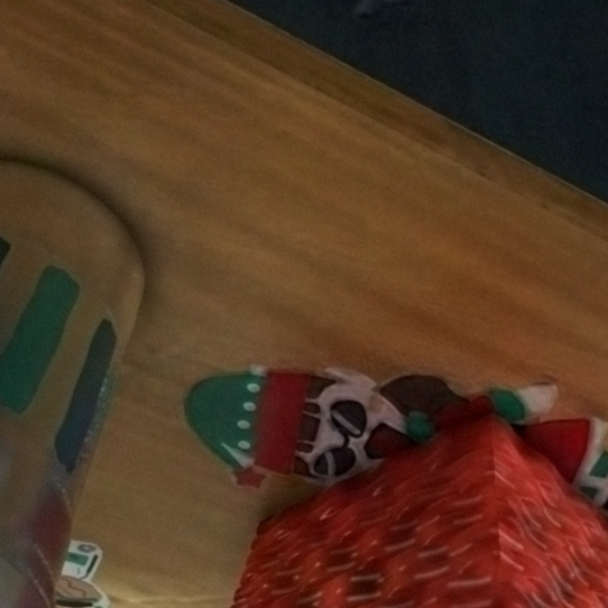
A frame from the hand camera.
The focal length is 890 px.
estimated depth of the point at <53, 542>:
19.4 cm.
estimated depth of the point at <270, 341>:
28.2 cm.
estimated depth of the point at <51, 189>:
24.2 cm.
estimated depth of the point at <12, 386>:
19.6 cm.
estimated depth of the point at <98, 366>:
22.6 cm.
